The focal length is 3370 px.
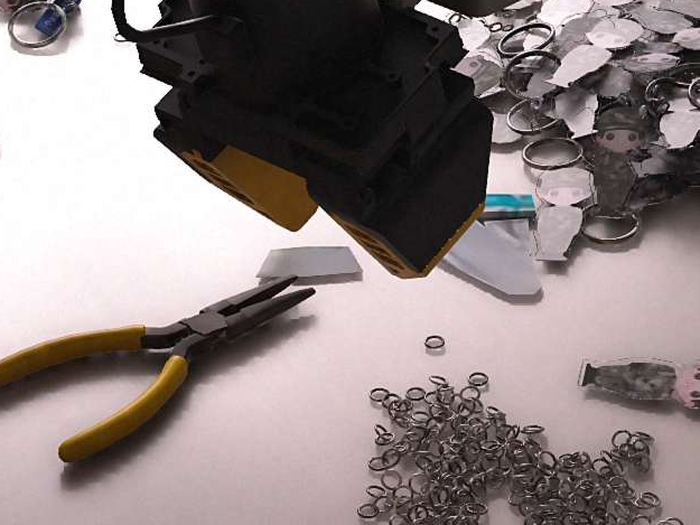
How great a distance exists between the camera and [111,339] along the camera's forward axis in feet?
4.032

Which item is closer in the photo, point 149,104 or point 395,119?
point 395,119

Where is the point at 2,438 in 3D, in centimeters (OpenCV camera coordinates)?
(-12.4, 6.3, 119.7)

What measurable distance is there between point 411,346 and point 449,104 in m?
0.179

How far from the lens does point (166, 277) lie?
1.272 metres

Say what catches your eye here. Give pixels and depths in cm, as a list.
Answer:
- yellow handled needle nose pliers (205, 330): 122.9 cm

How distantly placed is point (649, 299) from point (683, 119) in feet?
0.307

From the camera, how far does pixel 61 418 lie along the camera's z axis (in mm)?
1205

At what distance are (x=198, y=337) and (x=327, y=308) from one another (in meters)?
0.055

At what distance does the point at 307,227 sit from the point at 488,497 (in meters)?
0.175

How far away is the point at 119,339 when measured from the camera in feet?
4.034

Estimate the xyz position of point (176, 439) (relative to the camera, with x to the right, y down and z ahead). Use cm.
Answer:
(-6.2, 6.3, 119.4)

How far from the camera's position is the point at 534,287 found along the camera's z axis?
1.258 m

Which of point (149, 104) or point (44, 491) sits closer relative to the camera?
point (44, 491)

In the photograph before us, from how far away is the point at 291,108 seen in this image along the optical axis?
1.051 m

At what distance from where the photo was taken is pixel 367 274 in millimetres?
1270

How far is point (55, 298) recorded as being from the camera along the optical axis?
1263mm
